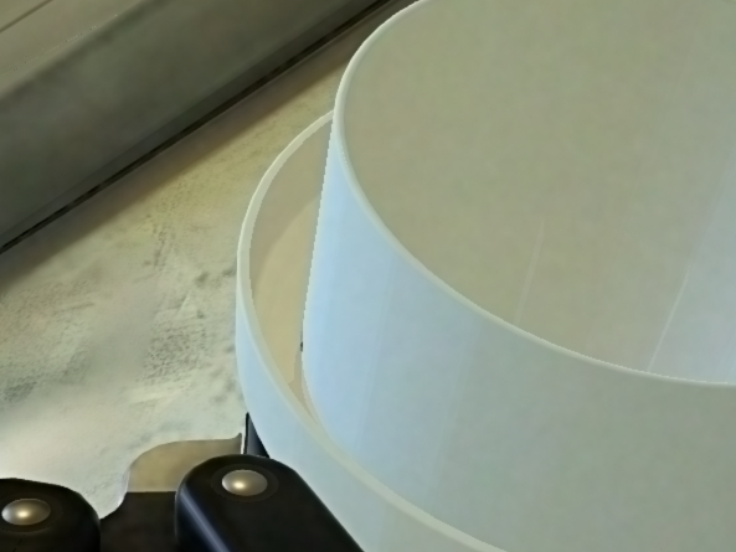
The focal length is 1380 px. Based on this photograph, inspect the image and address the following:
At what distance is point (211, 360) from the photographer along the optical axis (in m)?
0.396

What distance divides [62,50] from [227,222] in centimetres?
8.2

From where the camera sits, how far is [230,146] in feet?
1.613

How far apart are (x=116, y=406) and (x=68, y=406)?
17mm

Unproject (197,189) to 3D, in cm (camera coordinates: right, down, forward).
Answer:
(-5.9, -3.0, 47.6)

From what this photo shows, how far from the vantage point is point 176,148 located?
1.654 ft

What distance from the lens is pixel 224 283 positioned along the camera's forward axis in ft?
1.395

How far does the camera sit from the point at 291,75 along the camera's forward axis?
518 mm

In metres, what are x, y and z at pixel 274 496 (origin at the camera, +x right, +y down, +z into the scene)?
(-0.008, 0.019, 0.118)

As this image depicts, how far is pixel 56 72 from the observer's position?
46.2 centimetres

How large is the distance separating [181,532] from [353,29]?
42.8 centimetres

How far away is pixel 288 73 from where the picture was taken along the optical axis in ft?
1.705

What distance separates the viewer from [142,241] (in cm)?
46.1

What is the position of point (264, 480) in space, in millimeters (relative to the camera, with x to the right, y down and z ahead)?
(-9, 18, 120)

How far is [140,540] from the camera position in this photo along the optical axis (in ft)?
0.393

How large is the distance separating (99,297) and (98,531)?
334 mm
